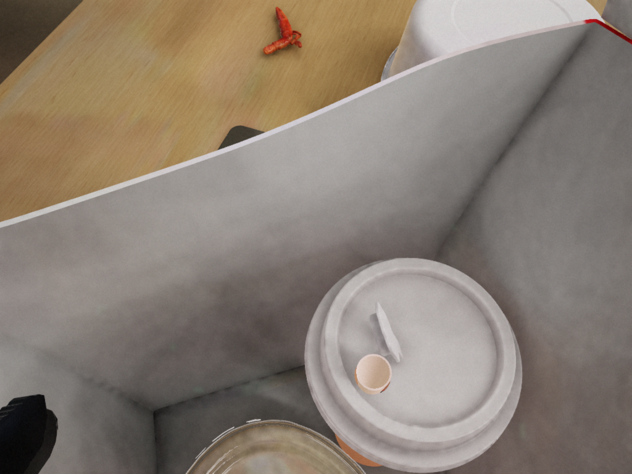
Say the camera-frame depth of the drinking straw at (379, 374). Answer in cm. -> 21.1
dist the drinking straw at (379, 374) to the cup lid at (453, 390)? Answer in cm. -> 3.4
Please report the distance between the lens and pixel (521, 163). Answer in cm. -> 18.4
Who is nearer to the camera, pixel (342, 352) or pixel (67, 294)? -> pixel (67, 294)
